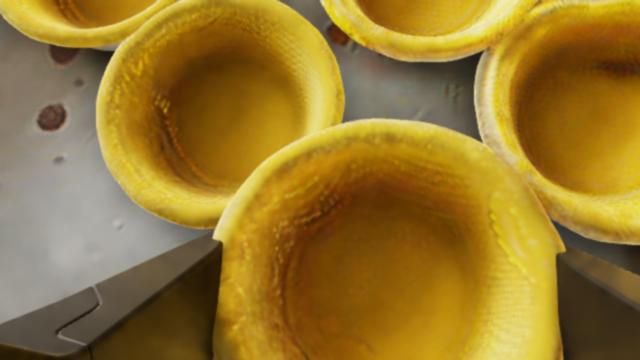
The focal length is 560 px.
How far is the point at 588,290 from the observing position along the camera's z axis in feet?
0.28

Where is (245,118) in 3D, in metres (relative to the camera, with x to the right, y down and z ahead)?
(-0.021, -0.017, 0.155)

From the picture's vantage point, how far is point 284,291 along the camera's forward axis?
0.11 m

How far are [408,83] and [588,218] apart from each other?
61 mm

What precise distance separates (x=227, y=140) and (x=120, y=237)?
39 mm

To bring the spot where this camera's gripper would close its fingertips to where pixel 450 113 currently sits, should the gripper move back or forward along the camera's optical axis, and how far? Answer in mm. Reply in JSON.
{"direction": "forward", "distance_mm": 43}

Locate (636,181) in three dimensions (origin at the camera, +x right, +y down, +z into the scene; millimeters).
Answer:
(80, 0, 141)

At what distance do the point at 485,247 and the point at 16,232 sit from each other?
125mm

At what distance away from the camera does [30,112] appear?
0.540ft

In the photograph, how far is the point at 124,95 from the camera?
145mm

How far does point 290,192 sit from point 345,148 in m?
0.01

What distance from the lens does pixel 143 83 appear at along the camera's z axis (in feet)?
0.49

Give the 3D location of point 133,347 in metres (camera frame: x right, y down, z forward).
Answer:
(-0.024, 0.021, 0.070)

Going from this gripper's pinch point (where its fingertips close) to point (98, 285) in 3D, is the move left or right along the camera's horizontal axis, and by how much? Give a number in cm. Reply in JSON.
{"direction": "left", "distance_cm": 4.3}

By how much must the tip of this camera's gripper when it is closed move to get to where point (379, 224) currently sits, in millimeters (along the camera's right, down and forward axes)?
(1, -7, 7)

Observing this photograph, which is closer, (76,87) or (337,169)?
(337,169)

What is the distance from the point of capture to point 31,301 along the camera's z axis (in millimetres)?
147

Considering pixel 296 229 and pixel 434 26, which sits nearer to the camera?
pixel 296 229

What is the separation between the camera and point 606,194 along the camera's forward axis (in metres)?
0.14

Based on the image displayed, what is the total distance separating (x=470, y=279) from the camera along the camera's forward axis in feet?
0.37

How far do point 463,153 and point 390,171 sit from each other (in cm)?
1.5

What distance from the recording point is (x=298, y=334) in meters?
0.11

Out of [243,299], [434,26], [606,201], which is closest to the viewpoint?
[243,299]

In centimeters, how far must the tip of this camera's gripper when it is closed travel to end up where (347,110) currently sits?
5.9

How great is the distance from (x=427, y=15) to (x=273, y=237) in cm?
8.7

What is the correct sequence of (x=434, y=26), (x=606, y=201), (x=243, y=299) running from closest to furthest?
(x=243, y=299) < (x=606, y=201) < (x=434, y=26)

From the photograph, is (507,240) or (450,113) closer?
(507,240)
